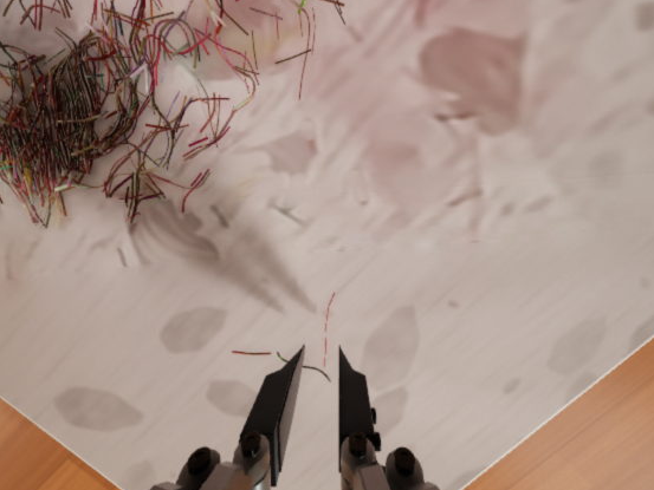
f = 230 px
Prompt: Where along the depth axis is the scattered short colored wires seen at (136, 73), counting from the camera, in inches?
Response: Around 5.1 in.

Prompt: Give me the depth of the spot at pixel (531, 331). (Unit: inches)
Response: It's 5.7 in away.

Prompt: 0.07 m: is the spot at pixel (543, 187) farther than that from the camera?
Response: Yes

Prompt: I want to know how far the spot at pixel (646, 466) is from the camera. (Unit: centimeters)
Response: It's roughly 49.7 cm from the lens.

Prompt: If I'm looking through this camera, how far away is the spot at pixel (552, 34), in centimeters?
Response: It's 11.4 cm away.

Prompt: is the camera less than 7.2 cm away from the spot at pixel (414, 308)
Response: No

